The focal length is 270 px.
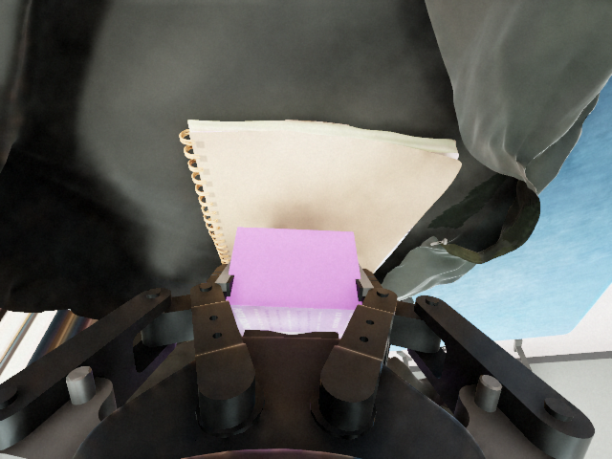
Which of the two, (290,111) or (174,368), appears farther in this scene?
(174,368)

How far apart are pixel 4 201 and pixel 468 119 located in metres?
0.265

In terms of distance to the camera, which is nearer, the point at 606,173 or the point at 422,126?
the point at 422,126

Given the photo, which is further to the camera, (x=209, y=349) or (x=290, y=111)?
(x=290, y=111)

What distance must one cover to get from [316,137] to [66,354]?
0.397 feet

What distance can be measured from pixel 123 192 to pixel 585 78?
0.259 m

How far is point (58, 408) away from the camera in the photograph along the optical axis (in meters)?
0.064

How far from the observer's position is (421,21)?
0.104m

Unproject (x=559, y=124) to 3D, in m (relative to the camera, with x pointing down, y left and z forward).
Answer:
(-0.053, -0.129, 0.136)

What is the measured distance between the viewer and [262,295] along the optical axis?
12.0cm

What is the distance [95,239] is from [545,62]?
0.320 meters

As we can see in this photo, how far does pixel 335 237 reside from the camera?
14.2 cm

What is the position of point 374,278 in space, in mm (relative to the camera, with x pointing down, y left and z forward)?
(25, -35, 137)

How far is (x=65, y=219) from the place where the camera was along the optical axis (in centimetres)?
21.0

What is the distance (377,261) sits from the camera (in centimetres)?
22.9

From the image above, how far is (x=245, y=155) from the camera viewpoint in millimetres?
136

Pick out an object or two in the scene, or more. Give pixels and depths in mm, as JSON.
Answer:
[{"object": "spiral notebook", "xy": [319, 163], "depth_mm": 143}]

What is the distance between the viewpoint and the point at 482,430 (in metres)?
0.064
